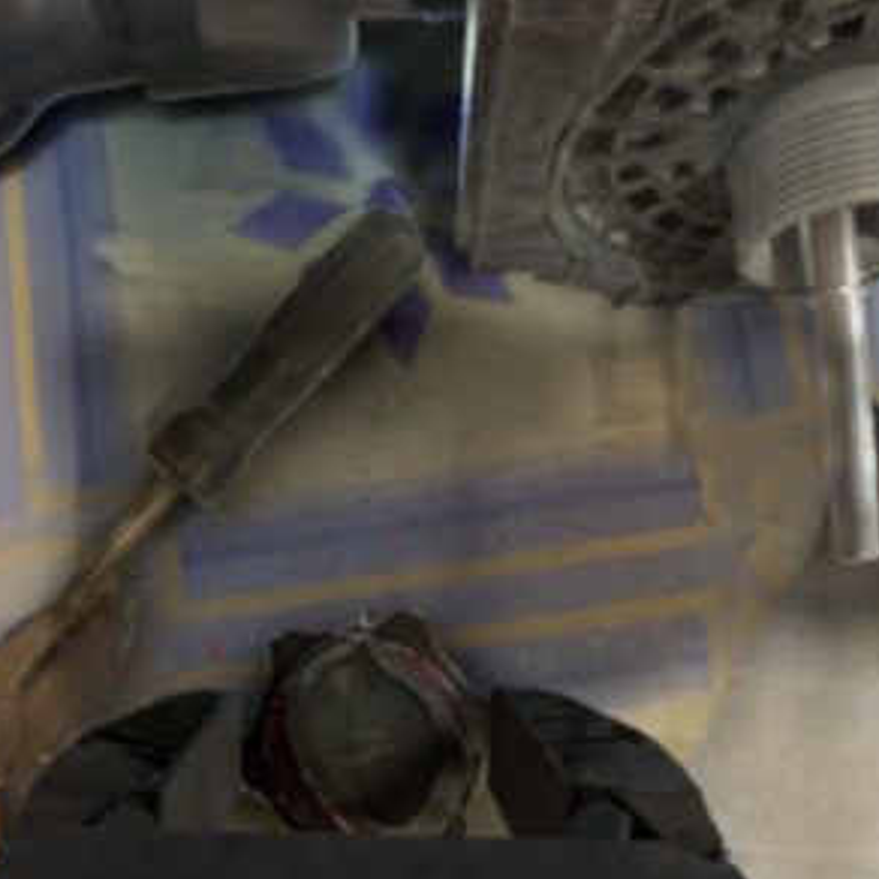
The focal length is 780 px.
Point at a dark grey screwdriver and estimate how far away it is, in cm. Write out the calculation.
Pixel: (359, 287)
Opposite edges: (64, 598), (413, 226)
Size in the image = √((413 − 64)² + (598 − 226)²) = 510 px
Real size ≈ 13.4 cm
Depth = focal length × real size / size in the image = 780 × 13.4 / 510 = 20.5 cm
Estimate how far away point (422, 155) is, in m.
0.230
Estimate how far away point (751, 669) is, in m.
0.209
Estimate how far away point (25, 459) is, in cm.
22.0
